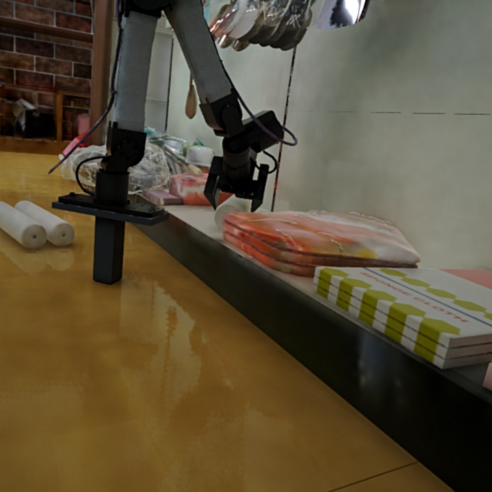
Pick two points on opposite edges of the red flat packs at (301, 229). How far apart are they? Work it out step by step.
Physical span ~ 30.3 cm
Opposite edges: (232, 223), (405, 240)
Span in pixels = sqrt((405 - 232)**2 + (240 - 223)**2) = 174 px
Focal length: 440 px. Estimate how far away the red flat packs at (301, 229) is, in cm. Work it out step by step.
Distance from the camera = focal length * physical span / span in pixels = 440 * 30.3 / 174 = 76.6 cm
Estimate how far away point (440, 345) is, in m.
0.446
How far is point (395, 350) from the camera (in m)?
0.490
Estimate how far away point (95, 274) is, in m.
0.871
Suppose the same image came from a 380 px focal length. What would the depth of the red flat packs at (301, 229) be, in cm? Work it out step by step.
Distance from the camera = focal length * physical span / span in pixels = 380 * 30.3 / 174 = 66.2 cm
